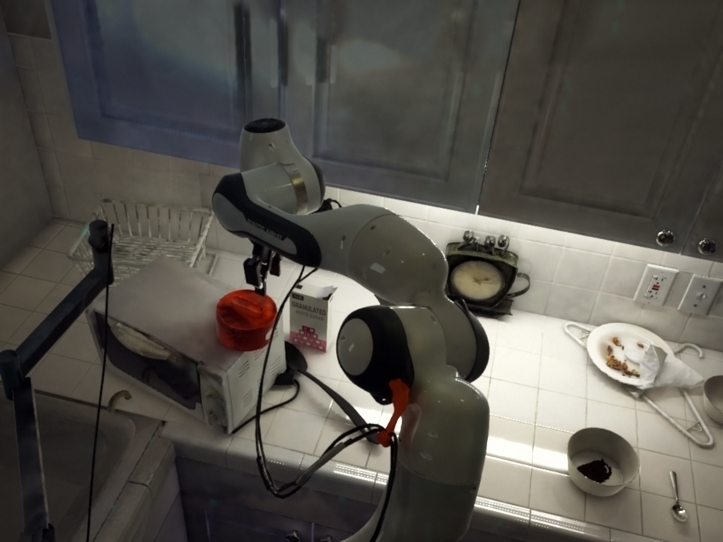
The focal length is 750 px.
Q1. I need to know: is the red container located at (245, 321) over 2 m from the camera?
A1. Nope

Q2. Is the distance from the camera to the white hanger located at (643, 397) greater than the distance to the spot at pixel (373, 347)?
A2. Yep

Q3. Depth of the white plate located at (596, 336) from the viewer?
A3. 1.84 m

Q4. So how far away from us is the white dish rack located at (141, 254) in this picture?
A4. 2.01 m

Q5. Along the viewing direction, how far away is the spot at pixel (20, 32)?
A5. 1.78 m

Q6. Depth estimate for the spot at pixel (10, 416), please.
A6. 1.62 m

